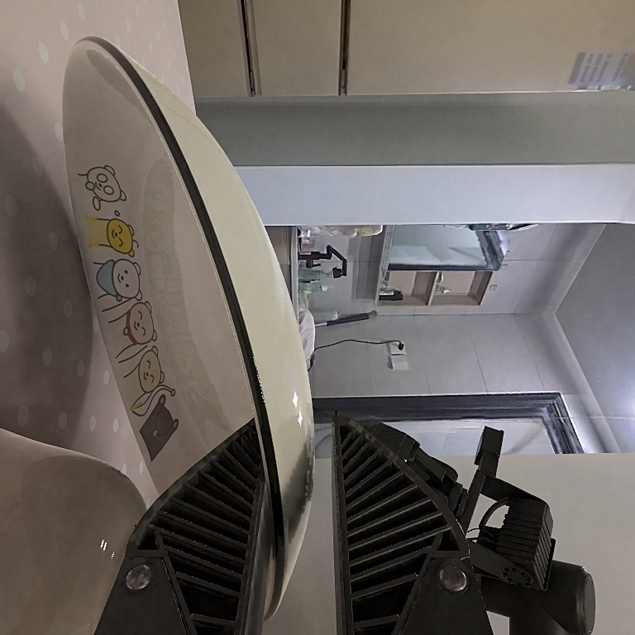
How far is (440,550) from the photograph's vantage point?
0.305 feet

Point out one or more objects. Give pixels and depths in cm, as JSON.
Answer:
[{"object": "white plate", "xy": [149, 174], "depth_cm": 20.4}]

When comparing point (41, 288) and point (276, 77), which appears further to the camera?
point (276, 77)

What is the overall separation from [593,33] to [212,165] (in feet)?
5.000

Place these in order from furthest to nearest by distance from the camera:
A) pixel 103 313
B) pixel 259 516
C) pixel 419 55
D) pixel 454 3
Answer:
pixel 419 55 → pixel 454 3 → pixel 103 313 → pixel 259 516

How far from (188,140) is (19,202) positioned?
137mm

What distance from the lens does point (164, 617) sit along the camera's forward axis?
0.079 metres

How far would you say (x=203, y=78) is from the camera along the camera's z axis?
130.3 cm

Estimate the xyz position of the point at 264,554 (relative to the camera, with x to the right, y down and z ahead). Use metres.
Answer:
(-0.012, 0.052, 0.105)

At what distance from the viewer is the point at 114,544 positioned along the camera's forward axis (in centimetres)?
15.1

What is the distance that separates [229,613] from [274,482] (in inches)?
1.04

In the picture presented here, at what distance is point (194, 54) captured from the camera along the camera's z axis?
1256 millimetres

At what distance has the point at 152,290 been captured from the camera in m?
0.252

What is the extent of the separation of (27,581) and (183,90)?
497 mm

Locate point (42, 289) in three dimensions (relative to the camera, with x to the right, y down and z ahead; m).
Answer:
(-0.126, -0.013, 0.219)

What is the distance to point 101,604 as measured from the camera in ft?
0.457

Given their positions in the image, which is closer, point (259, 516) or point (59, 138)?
point (259, 516)

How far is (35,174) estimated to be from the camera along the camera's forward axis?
0.215 m
